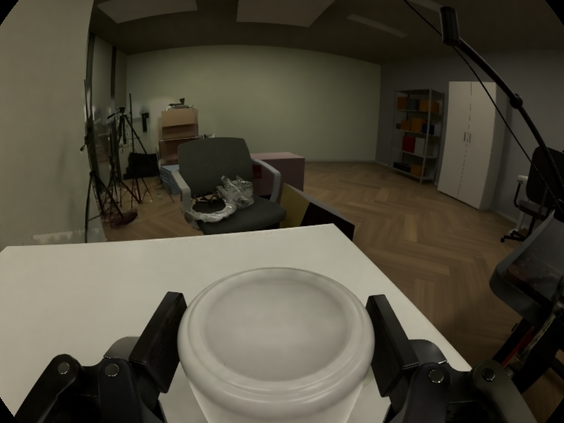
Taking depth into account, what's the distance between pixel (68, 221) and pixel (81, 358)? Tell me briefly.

Roughly 60.9 in in a straight line.

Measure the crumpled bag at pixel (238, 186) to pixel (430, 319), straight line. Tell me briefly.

About 52.1 in.

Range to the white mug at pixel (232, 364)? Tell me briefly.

Estimated at 2.2 in.

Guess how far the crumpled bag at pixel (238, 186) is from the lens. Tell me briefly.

50.3 in.

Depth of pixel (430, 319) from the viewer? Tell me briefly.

Roughly 39.6 in.

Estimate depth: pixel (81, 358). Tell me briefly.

Depth: 5.4 in.

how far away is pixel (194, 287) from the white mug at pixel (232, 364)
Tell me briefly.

Somewhere around 9.4 in.

